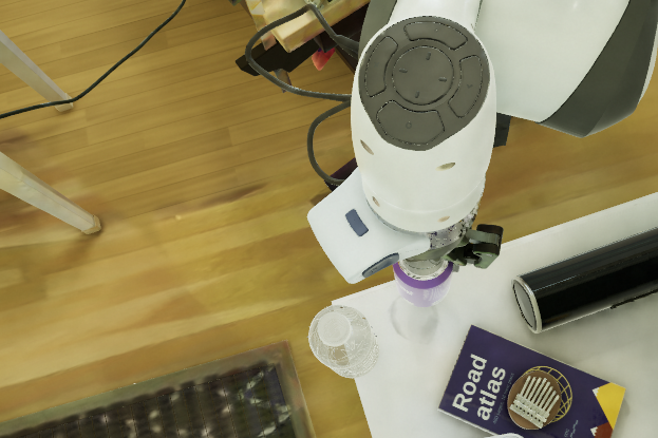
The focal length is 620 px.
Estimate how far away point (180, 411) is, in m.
1.392
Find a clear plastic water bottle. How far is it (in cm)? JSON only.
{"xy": [358, 364], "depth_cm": 64.0}
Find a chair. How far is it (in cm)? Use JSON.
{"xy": [39, 193], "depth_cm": 128.8}
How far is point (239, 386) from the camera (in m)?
1.403
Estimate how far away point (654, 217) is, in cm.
80.0
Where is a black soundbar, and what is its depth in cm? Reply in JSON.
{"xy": [635, 256], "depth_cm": 69.9}
